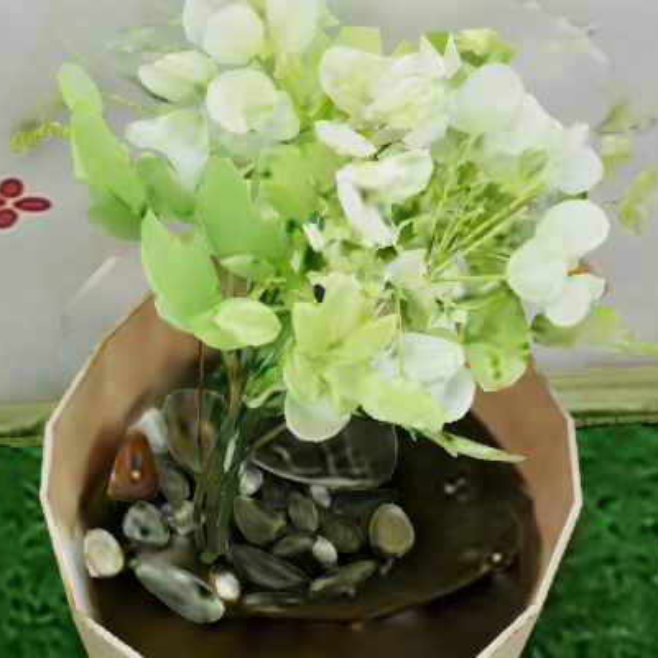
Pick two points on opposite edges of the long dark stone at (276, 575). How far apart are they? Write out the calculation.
Real span ≈ 3.2 cm
Edges: (230, 552), (303, 588)
Span in pixels = sqrt((303 - 230)^2 + (588 - 552)^2) = 81 px
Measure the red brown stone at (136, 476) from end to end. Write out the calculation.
Real span ≈ 2.7 cm
Edges: (130, 501), (146, 436)
Span in pixels = sqrt((146 - 130)^2 + (501 - 436)^2) = 67 px
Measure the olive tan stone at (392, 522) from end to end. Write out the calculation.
Real span ≈ 2.2 cm
Edges: (392, 503), (392, 557)
Span in pixels = 557 - 503 = 54 px
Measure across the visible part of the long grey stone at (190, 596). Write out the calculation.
Real span ≈ 3.9 cm
Edges: (138, 562), (220, 616)
Span in pixels = sqrt((220 - 138)^2 + (616 - 562)^2) = 98 px
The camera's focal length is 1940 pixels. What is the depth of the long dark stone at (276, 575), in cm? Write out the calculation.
Distance = focal length * real span / span in pixels = 1940 * 3.2 / 81 = 76.6 cm
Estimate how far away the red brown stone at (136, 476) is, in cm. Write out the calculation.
Distance = focal length * real span / span in pixels = 1940 * 2.7 / 67 = 78.2 cm
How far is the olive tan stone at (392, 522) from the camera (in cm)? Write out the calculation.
Distance = focal length * real span / span in pixels = 1940 * 2.2 / 54 = 79.0 cm
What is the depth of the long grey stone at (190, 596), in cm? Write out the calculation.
Distance = focal length * real span / span in pixels = 1940 * 3.9 / 98 = 77.2 cm
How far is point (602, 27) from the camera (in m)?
0.750
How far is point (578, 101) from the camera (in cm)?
78.7
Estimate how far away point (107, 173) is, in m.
0.640
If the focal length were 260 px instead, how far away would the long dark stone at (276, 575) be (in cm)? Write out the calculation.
Distance = focal length * real span / span in pixels = 260 * 3.2 / 81 = 10.3 cm
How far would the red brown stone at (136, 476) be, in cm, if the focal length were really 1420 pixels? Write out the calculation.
Distance = focal length * real span / span in pixels = 1420 * 2.7 / 67 = 57.2 cm
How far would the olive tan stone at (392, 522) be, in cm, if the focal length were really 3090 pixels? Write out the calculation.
Distance = focal length * real span / span in pixels = 3090 * 2.2 / 54 = 125.9 cm
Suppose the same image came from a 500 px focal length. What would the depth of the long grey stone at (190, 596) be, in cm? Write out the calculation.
Distance = focal length * real span / span in pixels = 500 * 3.9 / 98 = 19.9 cm
